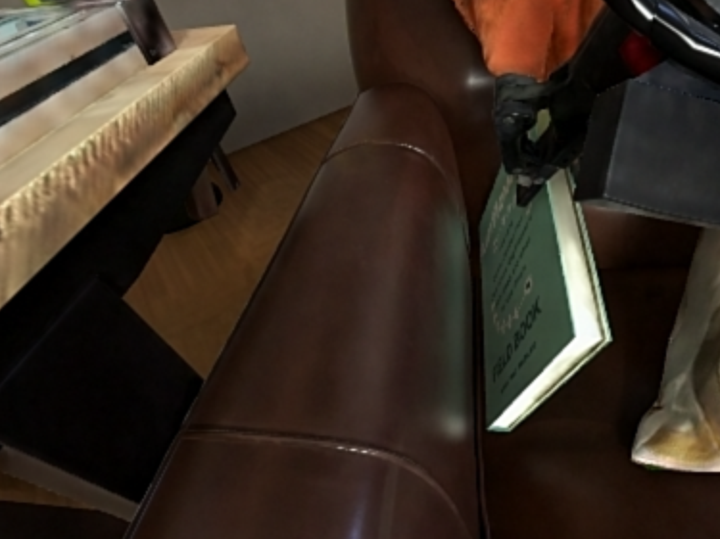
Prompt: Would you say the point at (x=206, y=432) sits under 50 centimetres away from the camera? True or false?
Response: true

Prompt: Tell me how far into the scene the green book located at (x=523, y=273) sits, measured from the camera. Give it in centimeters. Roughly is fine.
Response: 29 centimetres

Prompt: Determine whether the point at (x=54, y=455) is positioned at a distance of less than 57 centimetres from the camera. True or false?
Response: true

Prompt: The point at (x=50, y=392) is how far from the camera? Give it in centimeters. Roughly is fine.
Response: 25 centimetres

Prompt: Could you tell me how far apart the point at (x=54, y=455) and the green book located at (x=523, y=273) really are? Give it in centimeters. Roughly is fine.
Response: 31 centimetres

